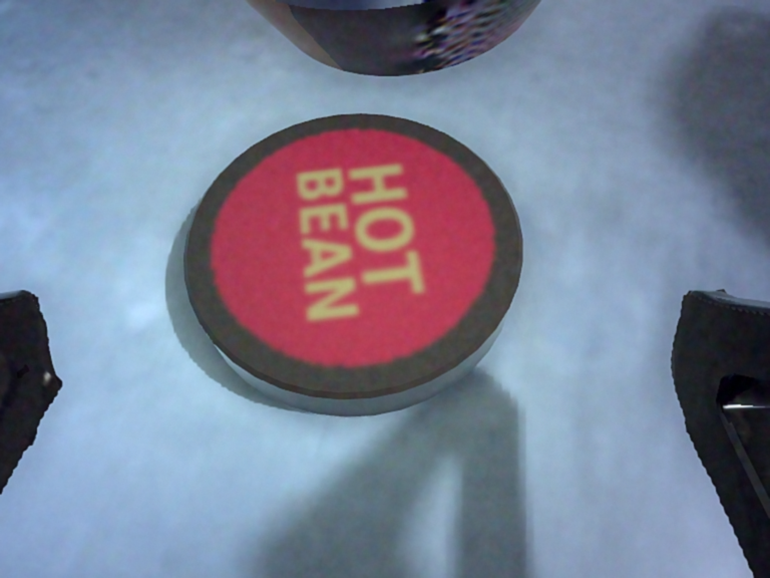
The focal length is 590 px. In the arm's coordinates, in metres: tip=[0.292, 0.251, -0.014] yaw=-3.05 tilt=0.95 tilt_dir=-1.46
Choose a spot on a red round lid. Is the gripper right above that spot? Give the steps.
Red round lid: pixel (350, 228)
Going straight down, the gripper lands at: (370, 388)
Offset right in the image ≈ -0.005 m
Offset up in the image ≈ 0.036 m
Image right, in the arm's axes = (cos(yaw), sin(yaw)) = (cos(-3.05), sin(-3.05)) = (-0.996, -0.091)
Image up, in the arm's axes = (-sin(yaw), cos(yaw)) = (0.091, -0.996)
Move = offset right * image right + offset up * image up = -0.005 * (-0.996, -0.091) + 0.036 * (0.091, -0.996) = (0.008, -0.035) m
Target = tip + move = (0.292, 0.251) + (0.008, -0.035) = (0.300, 0.216) m
Length of the move = sqrt(0.008^2 + (-0.035)^2) = 0.036 m
Lined up (within 0.02 m)? 0.036 >= 0.02, so no
